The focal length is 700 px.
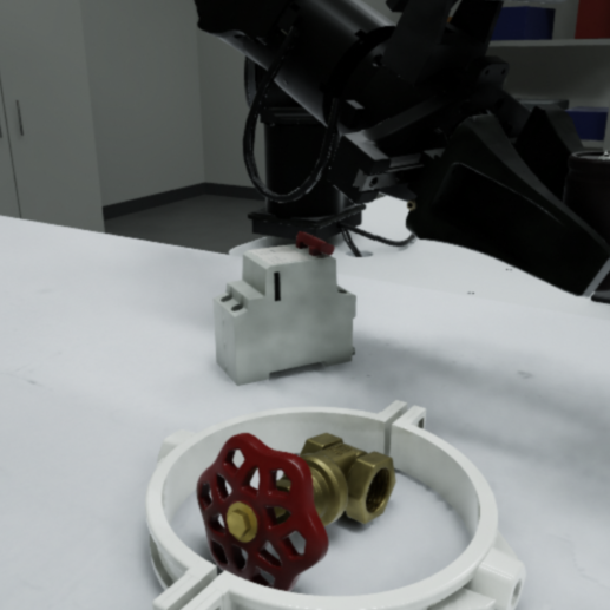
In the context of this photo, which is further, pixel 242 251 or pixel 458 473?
pixel 242 251

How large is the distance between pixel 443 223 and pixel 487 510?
11.4 cm

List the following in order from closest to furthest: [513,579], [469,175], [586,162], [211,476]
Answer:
[513,579], [211,476], [586,162], [469,175]

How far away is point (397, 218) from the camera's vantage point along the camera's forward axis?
2.571 ft

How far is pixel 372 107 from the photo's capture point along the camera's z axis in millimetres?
308

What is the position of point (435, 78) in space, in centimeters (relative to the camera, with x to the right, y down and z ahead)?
(5.5, -9.6, 29.8)

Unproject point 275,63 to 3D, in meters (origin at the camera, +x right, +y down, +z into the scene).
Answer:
(-0.014, -0.113, 0.328)

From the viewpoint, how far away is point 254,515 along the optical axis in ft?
0.710

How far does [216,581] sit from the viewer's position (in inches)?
7.92

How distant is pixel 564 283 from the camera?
10.53 inches

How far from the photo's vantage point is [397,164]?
0.274 metres

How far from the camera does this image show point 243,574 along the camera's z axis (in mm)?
224

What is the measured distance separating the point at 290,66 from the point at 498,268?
326 mm

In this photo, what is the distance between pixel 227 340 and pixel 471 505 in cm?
16.6

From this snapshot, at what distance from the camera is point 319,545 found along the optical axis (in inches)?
8.24

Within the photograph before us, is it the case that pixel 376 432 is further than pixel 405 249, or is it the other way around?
pixel 405 249

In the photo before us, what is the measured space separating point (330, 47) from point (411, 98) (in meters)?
0.050

